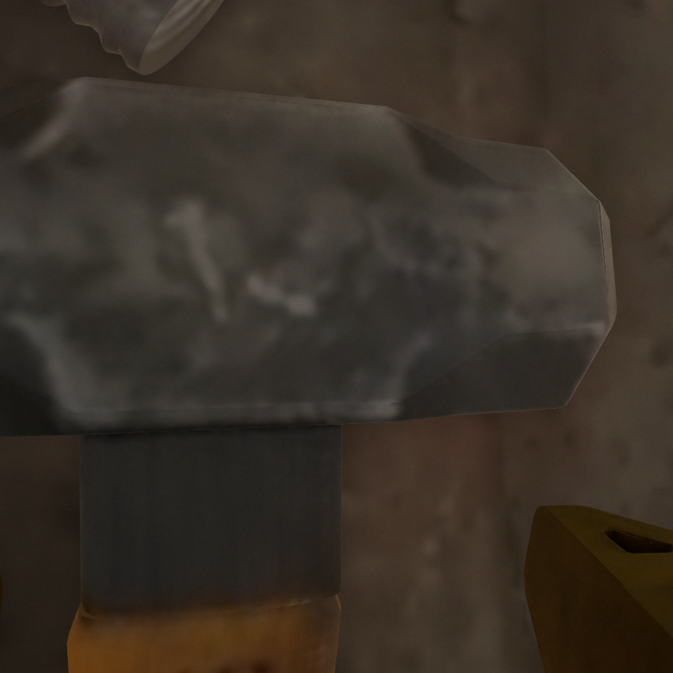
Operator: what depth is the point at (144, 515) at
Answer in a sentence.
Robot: As far as I can tell, the point at (144, 515) is 8.6 centimetres from the camera.
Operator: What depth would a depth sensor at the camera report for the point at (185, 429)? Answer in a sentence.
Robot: The point at (185, 429) sits 8.4 centimetres from the camera.
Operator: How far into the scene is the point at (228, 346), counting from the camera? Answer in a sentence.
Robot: The camera is separated from the point at (228, 346) by 8.4 centimetres.
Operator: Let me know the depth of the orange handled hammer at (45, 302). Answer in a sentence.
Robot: The scene depth at the orange handled hammer at (45, 302) is 7.8 centimetres.
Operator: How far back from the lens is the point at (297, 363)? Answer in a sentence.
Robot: The point at (297, 363) appears at a camera distance of 8.6 centimetres.
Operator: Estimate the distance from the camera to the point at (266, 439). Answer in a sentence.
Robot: The scene depth at the point at (266, 439) is 9.0 centimetres.
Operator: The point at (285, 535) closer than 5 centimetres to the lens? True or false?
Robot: false
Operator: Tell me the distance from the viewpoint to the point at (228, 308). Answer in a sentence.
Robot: The picture puts the point at (228, 308) at a depth of 8.4 centimetres.
